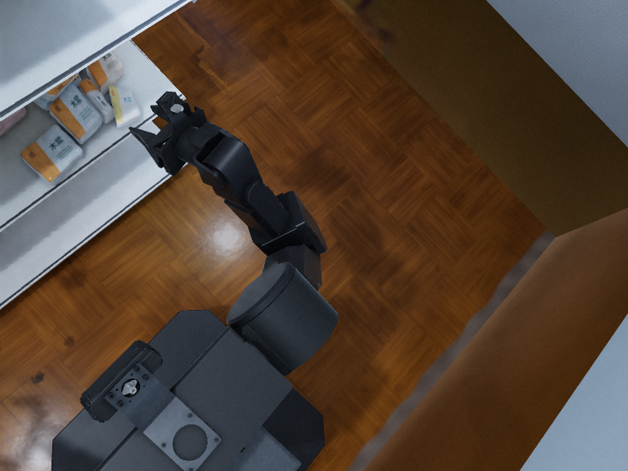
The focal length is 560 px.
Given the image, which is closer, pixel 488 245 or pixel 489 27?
pixel 489 27

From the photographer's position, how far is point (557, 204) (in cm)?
231.4

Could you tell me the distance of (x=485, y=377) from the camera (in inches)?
71.20

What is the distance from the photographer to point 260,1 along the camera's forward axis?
2.383m

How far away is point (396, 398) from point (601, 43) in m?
1.375

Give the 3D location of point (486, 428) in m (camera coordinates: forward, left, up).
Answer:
(1.527, -0.472, -0.530)

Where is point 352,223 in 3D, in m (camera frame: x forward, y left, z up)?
(2.206, -0.151, 0.047)

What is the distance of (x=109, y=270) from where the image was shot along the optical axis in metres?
1.915

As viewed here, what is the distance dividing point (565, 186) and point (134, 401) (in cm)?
203.8

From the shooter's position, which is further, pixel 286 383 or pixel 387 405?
pixel 387 405

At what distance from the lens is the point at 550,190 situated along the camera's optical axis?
2289 mm

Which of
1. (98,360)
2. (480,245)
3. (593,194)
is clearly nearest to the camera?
(98,360)

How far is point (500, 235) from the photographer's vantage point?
7.788 feet

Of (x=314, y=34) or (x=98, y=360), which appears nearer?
(x=98, y=360)

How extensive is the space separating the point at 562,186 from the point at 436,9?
0.858m

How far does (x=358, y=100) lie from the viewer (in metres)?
2.375

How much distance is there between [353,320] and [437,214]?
0.591 m

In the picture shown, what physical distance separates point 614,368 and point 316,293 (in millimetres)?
902

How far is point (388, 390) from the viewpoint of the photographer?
6.748ft

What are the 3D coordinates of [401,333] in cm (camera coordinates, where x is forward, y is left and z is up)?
(213.3, -33.7, -37.4)

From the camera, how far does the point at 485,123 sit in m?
2.301

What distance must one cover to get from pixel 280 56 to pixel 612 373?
171.1 centimetres

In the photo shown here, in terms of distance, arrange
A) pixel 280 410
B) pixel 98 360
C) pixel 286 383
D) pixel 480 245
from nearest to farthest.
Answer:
pixel 286 383 → pixel 280 410 → pixel 98 360 → pixel 480 245
